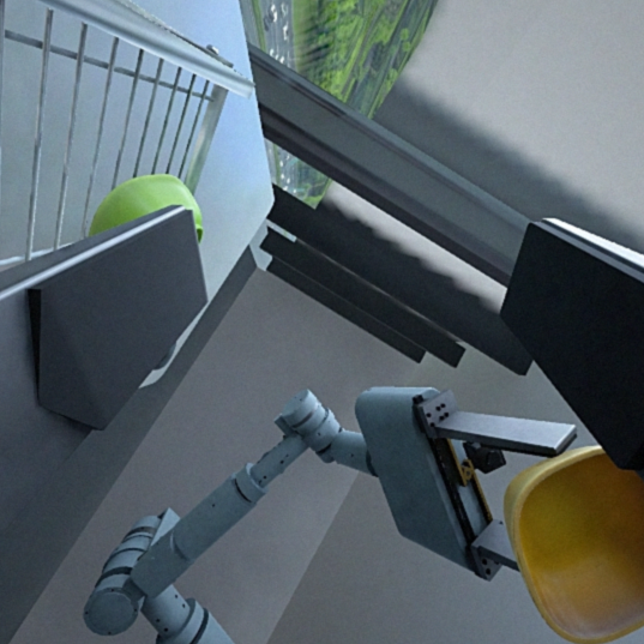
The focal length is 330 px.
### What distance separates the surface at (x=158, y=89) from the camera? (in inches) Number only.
15.4

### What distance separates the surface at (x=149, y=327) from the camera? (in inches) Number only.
2.8

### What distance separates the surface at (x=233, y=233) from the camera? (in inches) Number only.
35.9

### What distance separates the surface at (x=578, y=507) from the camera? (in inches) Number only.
8.4

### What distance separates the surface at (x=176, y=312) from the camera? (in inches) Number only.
3.3

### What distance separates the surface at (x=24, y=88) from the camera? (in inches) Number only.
10.6

